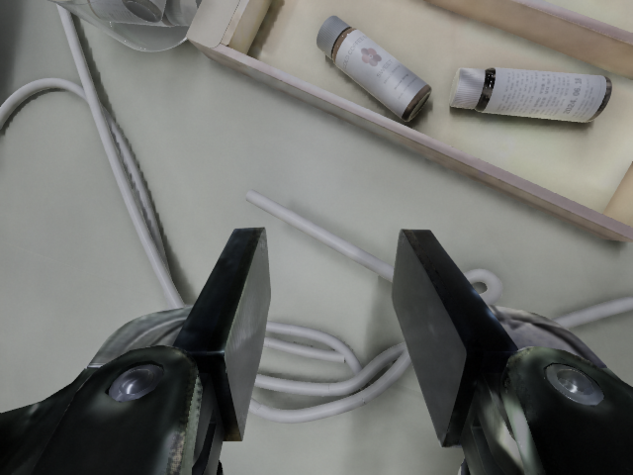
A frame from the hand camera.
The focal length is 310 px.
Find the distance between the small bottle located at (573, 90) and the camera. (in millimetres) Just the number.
166

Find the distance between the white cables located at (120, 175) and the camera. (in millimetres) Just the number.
228

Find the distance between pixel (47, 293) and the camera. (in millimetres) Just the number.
259

